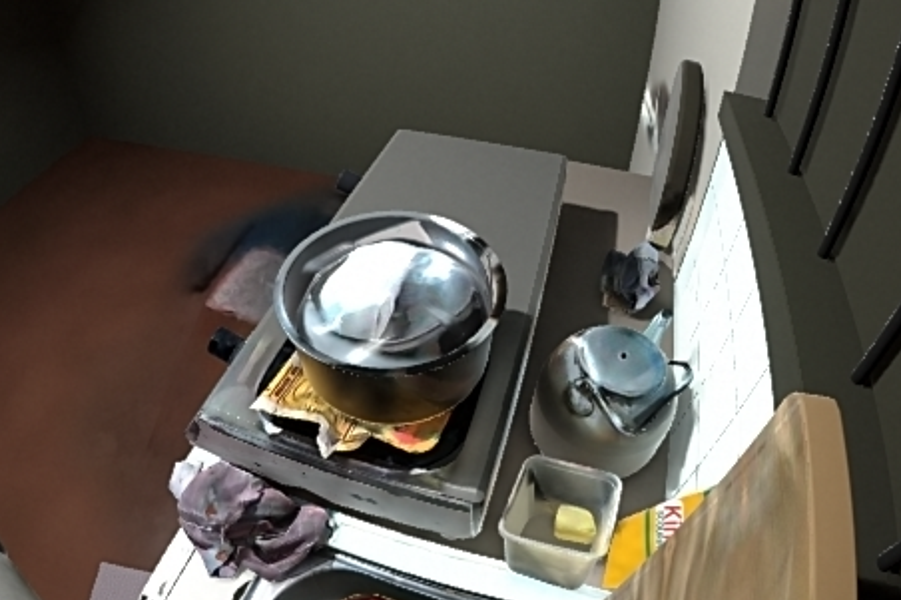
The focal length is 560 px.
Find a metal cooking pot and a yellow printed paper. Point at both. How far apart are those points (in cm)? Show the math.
Metal cooking pot: pixel (361, 280), depth ≈ 55.4 cm
Yellow printed paper: pixel (282, 397), depth ≈ 55.4 cm
Difference in the image plane ≈ 15.2 cm
Depth difference = 55.4 − 55.4 = 0.0 cm
Straight-line distance = √(difference in the image plane² + depth difference²) = √(15.2² + 0.0²) = 15.2 cm
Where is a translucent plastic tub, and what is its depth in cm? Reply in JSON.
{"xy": [569, 571], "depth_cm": 47.3}
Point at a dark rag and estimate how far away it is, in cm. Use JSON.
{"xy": [630, 290], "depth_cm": 81.4}
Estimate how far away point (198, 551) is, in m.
0.551
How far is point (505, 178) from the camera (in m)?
0.899
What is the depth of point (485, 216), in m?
0.821
